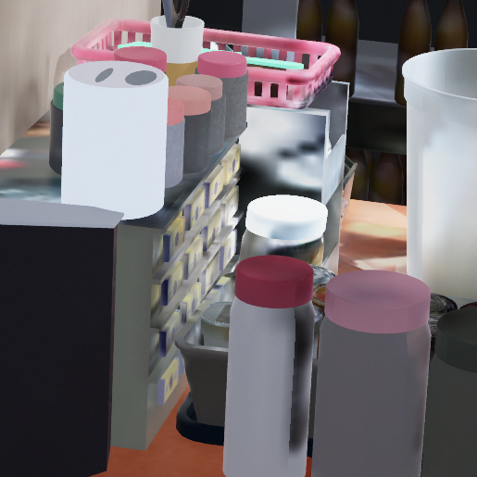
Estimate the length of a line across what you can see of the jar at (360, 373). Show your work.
Actual span ≈ 9.4 cm
Edges: (317, 371), (427, 378)
Apparent span = √((427 − 317)² + (378 − 371)²) = 110 px
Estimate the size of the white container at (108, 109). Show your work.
Actual span ≈ 13.5 cm
Edges: (111, 210), (116, 61)
Apparent span = √((116 − 111)² + (210 − 61)²) = 149 px
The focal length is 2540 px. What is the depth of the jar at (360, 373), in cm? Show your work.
Depth = focal length × actual span ÷ apparent span = 2540 × 9.4 ÷ 110 = 217.1 cm
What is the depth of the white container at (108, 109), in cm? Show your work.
Depth = focal length × actual span ÷ apparent span = 2540 × 13.5 ÷ 149 = 230.1 cm
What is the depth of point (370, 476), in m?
2.156
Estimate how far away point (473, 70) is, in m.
2.762
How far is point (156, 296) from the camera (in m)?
2.244
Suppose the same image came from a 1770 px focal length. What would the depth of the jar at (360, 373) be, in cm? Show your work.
Depth = focal length × actual span ÷ apparent span = 1770 × 9.4 ÷ 110 = 151.3 cm
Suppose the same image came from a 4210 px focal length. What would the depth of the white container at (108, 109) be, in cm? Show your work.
Depth = focal length × actual span ÷ apparent span = 4210 × 13.5 ÷ 149 = 381.4 cm
